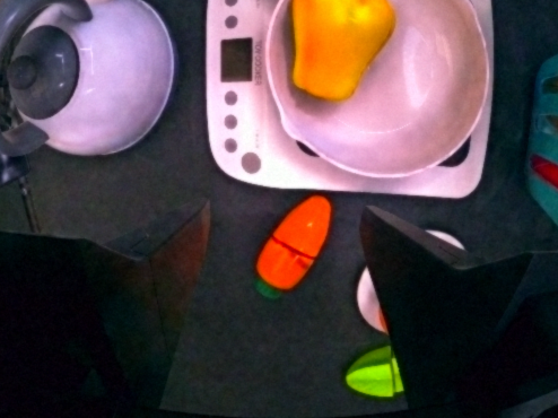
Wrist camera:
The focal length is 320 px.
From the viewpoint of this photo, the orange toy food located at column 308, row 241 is 210 mm away.
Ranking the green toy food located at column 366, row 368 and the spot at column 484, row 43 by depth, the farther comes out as the green toy food located at column 366, row 368.
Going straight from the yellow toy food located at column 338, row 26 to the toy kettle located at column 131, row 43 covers 115 mm.
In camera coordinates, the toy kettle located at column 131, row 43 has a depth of 154 mm.
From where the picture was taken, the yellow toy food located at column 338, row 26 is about 119 mm away.
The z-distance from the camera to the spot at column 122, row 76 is 156 mm.
